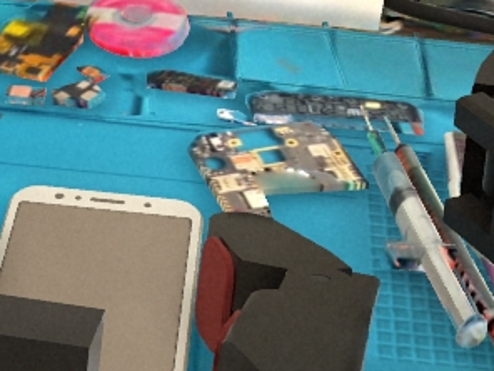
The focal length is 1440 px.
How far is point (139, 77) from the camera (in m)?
0.639
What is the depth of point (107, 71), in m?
0.641
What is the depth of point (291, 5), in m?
0.687
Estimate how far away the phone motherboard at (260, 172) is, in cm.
61.0
